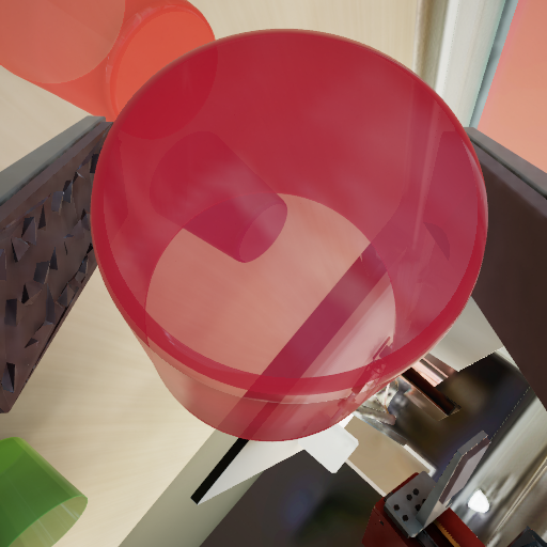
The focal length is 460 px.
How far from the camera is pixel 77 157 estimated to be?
7.0 cm

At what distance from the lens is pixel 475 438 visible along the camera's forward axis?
0.792 feet

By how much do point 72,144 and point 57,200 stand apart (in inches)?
0.60

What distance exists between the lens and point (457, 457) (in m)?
0.24

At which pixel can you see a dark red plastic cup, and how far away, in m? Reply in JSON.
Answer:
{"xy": [254, 235], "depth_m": 0.061}

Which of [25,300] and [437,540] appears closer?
[25,300]

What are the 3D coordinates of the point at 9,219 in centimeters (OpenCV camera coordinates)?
(-3.0, -0.6, 5.1)

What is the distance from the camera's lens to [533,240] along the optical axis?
2.28 inches

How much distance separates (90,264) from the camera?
0.07m

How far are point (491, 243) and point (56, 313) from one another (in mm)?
63

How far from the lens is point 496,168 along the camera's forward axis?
2.78 inches

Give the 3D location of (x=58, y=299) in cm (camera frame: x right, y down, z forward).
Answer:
(-3.0, 0.4, 6.4)

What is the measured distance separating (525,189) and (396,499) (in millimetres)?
300

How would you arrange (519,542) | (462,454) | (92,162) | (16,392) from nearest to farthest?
(16,392) < (92,162) < (462,454) < (519,542)

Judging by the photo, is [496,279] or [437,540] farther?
[437,540]

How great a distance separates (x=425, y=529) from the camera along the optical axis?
30.9cm

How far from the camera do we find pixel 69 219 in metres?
0.07

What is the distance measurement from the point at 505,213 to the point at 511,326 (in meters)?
0.02
